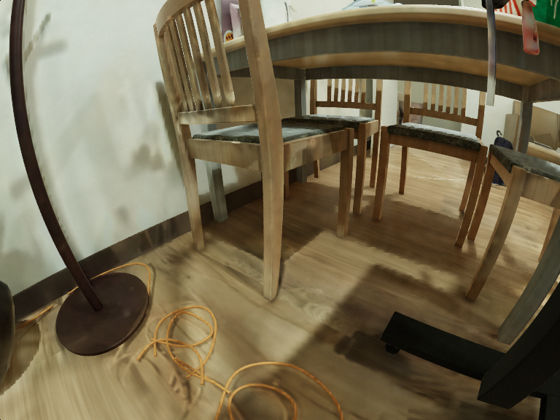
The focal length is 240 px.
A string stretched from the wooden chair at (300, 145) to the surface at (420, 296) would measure 23.1 inches.
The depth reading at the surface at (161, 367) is 18.0 inches.
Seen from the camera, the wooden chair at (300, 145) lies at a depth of 23.3 inches.
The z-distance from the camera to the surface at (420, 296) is 25.1 inches.
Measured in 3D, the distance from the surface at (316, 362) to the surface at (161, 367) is 15.1 inches.
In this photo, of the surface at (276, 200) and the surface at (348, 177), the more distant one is the surface at (348, 177).
